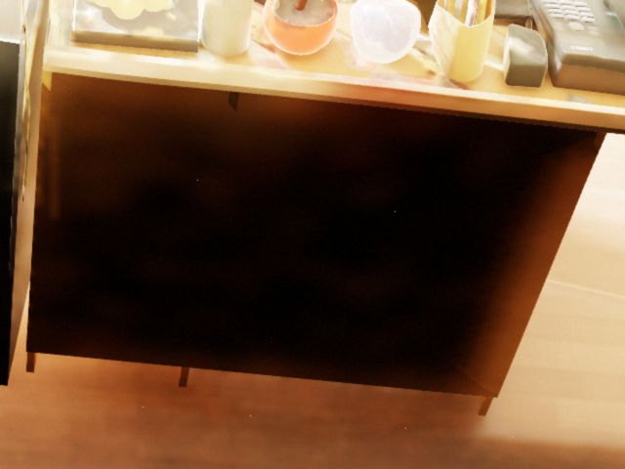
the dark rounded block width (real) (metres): 0.07
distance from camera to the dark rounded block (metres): 2.60
